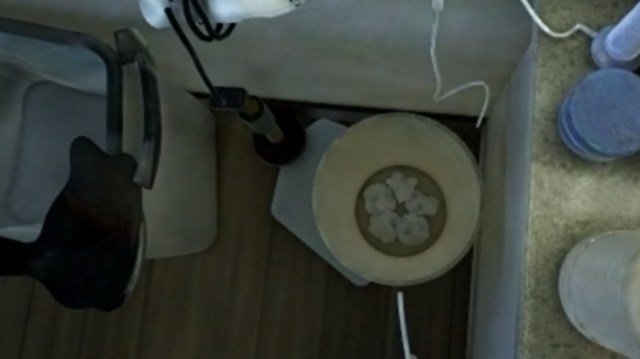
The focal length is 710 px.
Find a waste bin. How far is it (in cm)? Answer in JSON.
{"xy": [428, 199], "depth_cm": 139.4}
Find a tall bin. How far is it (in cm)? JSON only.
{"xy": [85, 174], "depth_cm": 89.6}
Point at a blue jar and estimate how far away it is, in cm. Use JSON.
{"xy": [610, 114], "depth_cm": 56.1}
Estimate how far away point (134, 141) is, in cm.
99.3
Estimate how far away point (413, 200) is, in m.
1.391
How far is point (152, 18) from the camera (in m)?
0.697
